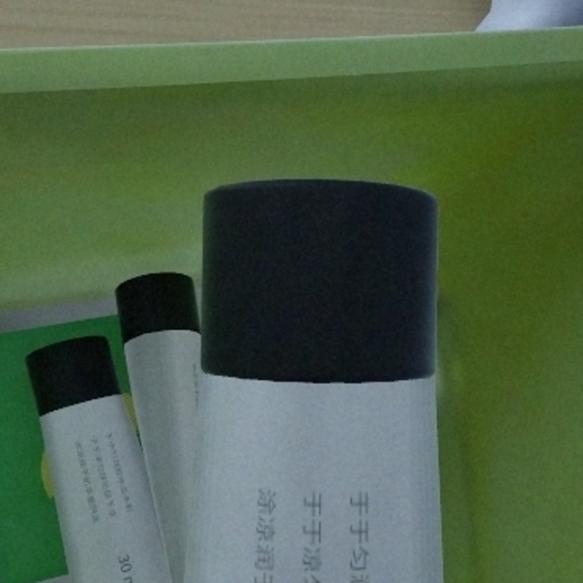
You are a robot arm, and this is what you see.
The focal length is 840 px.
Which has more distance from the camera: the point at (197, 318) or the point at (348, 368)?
the point at (197, 318)
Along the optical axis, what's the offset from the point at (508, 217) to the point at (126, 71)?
-0.09 meters
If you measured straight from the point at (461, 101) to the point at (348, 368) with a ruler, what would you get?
0.11 meters
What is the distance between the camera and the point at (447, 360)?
0.26 meters
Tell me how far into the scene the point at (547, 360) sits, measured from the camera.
0.22 meters
